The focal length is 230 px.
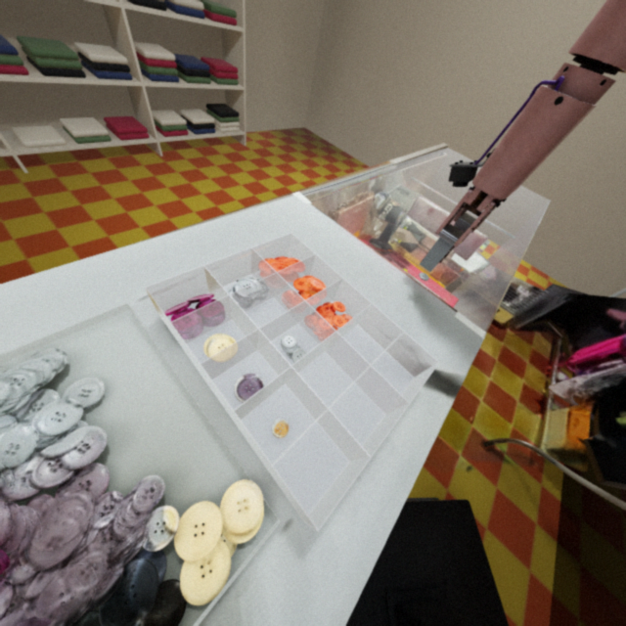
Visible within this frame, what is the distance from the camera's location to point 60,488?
0.508ft

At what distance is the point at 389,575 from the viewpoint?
0.68m

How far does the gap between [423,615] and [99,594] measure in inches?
32.80

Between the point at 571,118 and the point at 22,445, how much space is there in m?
0.48

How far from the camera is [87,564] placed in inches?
5.25

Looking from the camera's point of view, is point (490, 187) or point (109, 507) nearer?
point (109, 507)

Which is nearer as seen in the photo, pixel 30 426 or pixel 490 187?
pixel 30 426

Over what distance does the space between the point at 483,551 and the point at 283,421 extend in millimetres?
1049

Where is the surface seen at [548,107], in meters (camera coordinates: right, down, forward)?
(0.194, -0.170, 0.193)

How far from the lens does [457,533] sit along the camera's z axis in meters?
0.77

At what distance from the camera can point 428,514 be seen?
0.79 metres

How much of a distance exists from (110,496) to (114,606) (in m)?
0.06

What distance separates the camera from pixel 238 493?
168mm

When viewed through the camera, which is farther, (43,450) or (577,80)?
(577,80)

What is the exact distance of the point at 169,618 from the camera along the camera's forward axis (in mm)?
136

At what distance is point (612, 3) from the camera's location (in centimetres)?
16.8

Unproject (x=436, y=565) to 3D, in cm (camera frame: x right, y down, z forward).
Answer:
(37.8, 77.3, 71.3)
